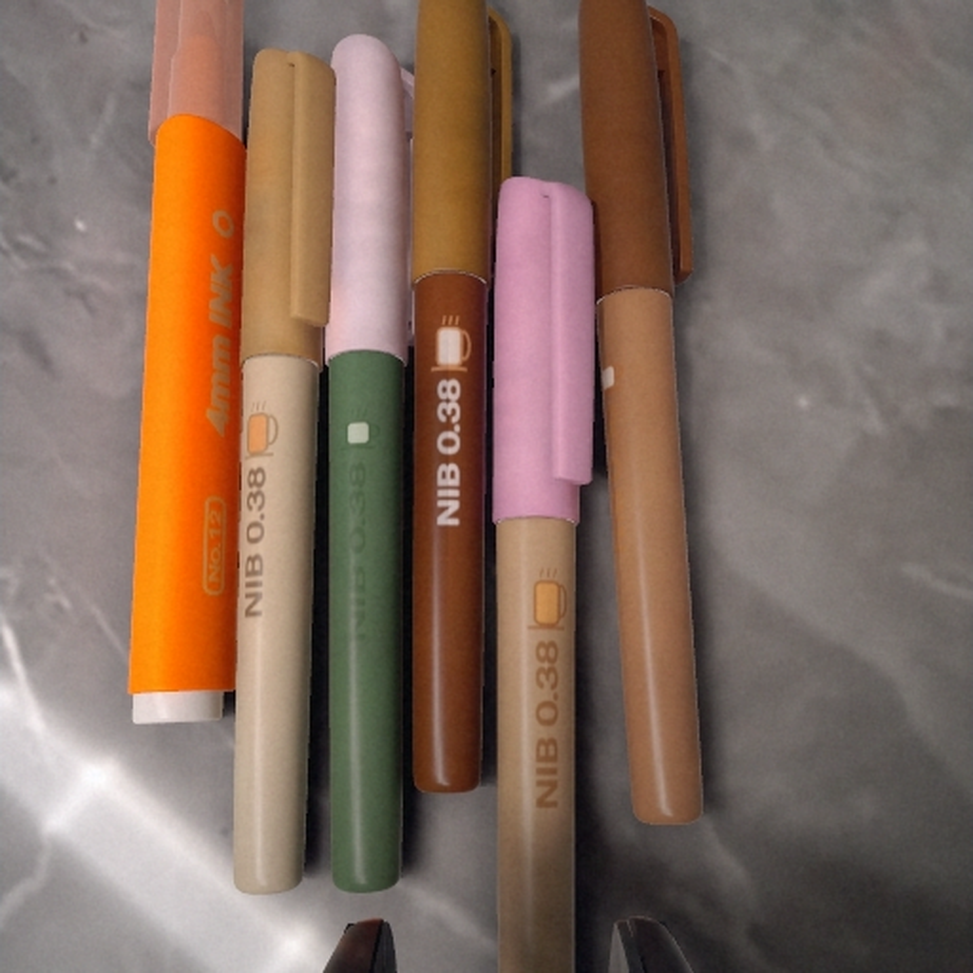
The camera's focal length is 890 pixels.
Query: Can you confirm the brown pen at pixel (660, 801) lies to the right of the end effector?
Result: yes
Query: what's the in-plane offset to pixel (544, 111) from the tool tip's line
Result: 0.008 metres right, 0.078 metres up
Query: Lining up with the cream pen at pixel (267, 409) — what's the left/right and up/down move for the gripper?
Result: 0.037 metres left, 0.038 metres up
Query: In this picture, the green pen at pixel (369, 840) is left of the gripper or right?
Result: left
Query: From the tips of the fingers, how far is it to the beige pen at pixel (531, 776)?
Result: 0.031 metres
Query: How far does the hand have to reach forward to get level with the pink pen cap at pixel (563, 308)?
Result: 0.070 metres
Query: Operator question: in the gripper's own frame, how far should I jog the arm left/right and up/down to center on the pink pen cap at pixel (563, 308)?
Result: 0.009 metres right, 0.053 metres up
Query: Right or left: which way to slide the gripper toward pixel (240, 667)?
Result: left
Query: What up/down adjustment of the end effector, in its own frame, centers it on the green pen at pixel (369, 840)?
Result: 0.011 metres down
